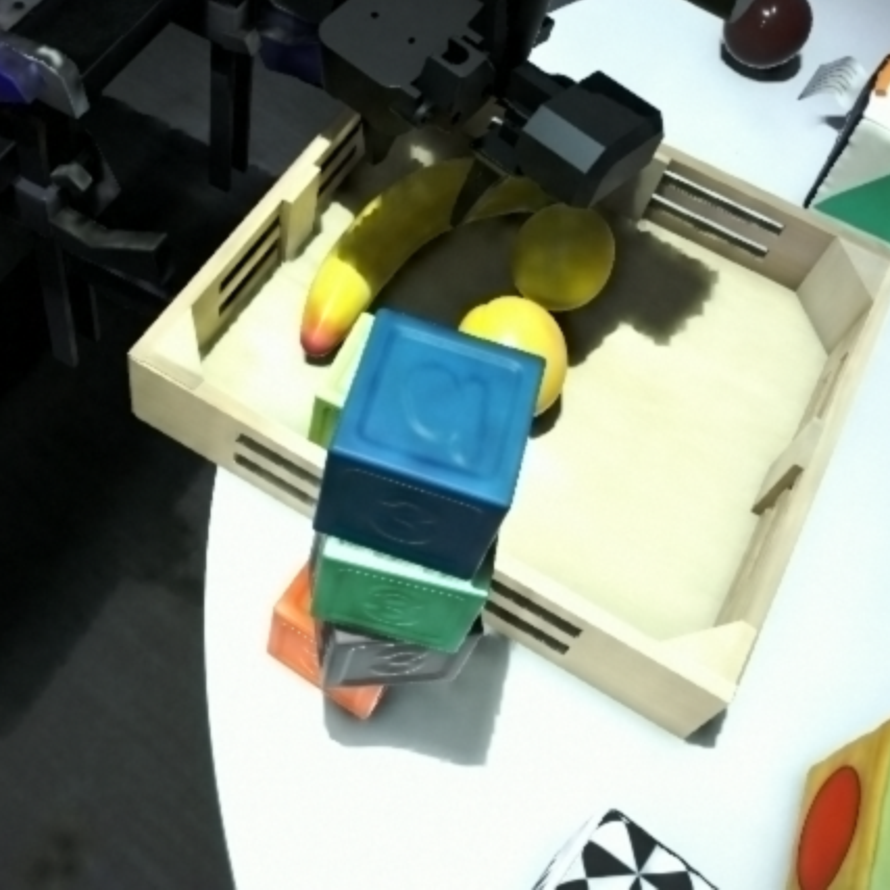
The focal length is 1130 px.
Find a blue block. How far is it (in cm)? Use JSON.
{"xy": [434, 492], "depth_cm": 31.2}
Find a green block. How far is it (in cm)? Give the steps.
Pixel: (376, 607)
Opposite edges: (321, 555), (489, 594)
Size in pixels = sqrt((489 - 321)^2 + (594 - 555)^2) = 172 px
Physical size: about 5.3 cm
Depth = focal length * physical size / size in pixels = 1130 * 5.3 / 172 = 34.8 cm
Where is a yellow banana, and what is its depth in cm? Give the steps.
Pixel: (430, 203)
Opposite edges: (354, 220), (400, 265)
Size in pixels = sqrt((400 - 354)^2 + (265 - 220)^2) = 64 px
Physical size: about 3.4 cm
Depth = focal length * physical size / size in pixels = 1130 * 3.4 / 64 = 60.0 cm
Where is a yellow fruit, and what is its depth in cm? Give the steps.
Pixel: (563, 278)
Opposite edges: (510, 256), (614, 256)
Size in pixels = 614 - 510 = 104 px
Physical size: about 5.3 cm
Depth = focal length * physical size / size in pixels = 1130 * 5.3 / 104 = 57.6 cm
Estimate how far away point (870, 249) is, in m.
0.585
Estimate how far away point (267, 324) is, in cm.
59.1
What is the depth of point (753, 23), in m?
0.697
